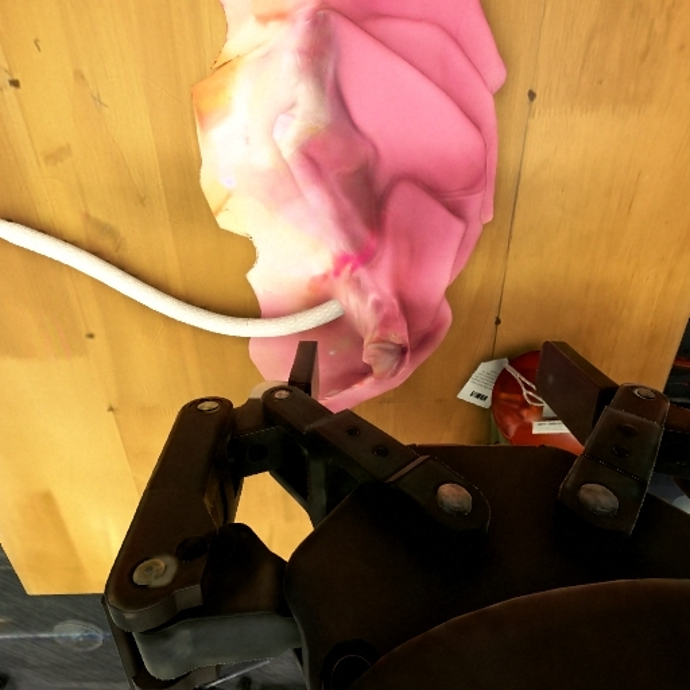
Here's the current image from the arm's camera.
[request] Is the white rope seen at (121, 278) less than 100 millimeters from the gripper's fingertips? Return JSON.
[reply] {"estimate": false}
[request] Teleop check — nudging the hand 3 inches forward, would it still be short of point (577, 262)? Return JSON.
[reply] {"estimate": true}
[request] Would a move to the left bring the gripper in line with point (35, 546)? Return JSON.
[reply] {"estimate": true}
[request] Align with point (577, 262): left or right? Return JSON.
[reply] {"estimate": "right"}
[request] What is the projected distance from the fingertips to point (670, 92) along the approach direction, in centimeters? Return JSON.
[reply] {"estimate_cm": 13.1}
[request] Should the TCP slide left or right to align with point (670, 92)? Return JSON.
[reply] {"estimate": "right"}
